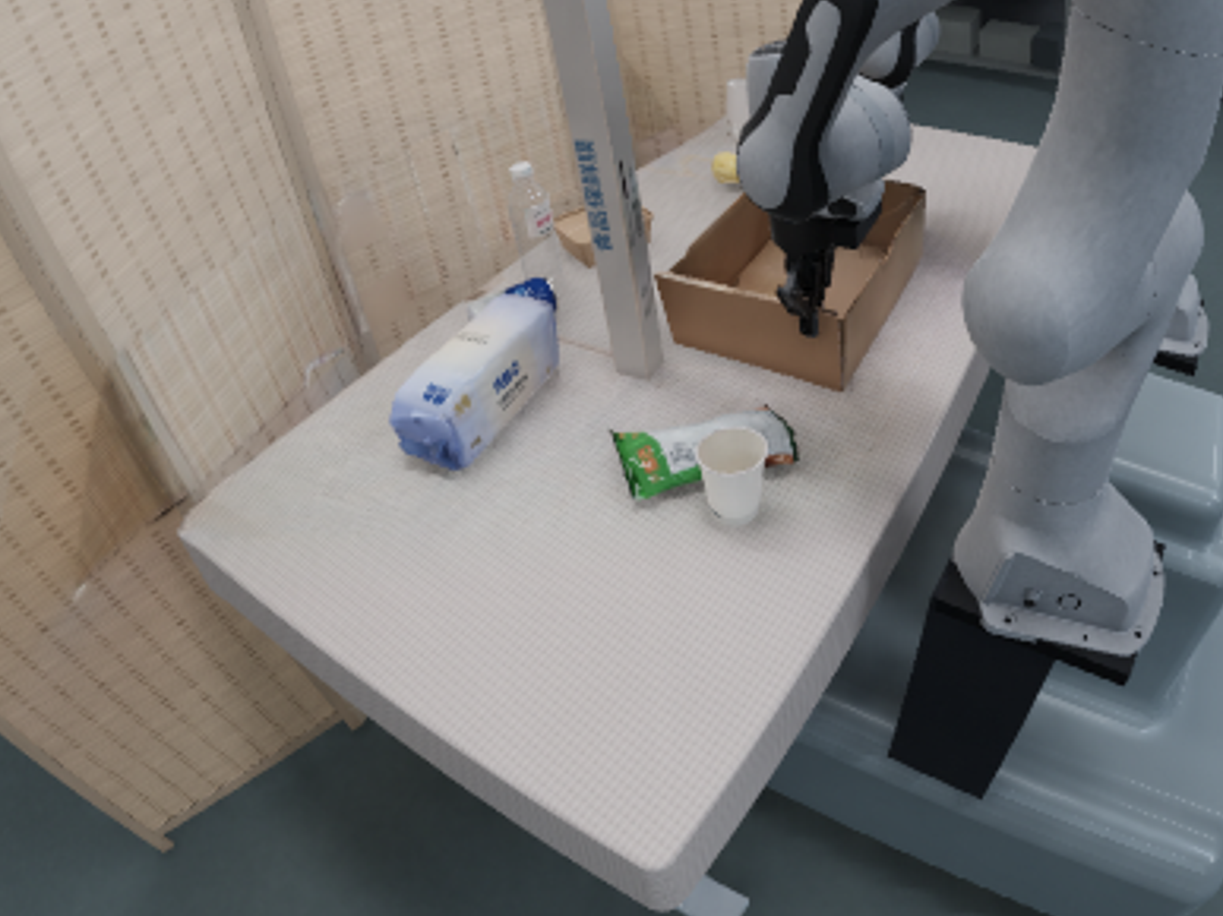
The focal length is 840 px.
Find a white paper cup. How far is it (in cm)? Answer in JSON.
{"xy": [731, 481], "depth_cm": 80.9}
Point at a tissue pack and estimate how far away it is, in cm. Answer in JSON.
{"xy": [425, 412], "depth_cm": 97.5}
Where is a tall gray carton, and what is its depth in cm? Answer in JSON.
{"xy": [611, 210], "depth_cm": 93.0}
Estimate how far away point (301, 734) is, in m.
1.480
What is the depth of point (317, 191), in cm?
140.1
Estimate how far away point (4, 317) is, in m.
0.877
